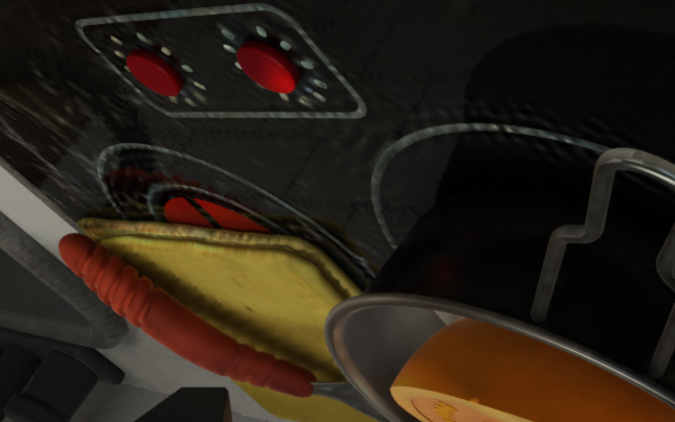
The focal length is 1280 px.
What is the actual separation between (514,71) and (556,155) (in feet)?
0.067

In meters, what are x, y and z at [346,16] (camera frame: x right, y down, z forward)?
(0.002, -0.031, 0.208)

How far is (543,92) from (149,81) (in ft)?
0.316

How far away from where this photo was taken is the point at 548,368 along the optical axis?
0.217m

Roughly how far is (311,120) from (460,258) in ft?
0.157

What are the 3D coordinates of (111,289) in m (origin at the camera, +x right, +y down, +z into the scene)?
(-0.060, 0.021, 0.347)

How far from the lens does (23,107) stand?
320 millimetres

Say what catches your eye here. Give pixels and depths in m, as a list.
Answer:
- red handled spoon (213,356): 0.342 m

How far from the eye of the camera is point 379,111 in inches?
8.99

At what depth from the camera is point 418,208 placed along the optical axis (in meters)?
0.253

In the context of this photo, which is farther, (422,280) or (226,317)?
(226,317)

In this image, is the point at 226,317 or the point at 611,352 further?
the point at 226,317

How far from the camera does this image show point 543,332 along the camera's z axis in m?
0.194

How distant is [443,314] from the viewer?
0.899 ft

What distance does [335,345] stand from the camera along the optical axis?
0.248 metres

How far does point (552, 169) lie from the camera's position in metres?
0.214

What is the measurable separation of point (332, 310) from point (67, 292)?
0.762 ft
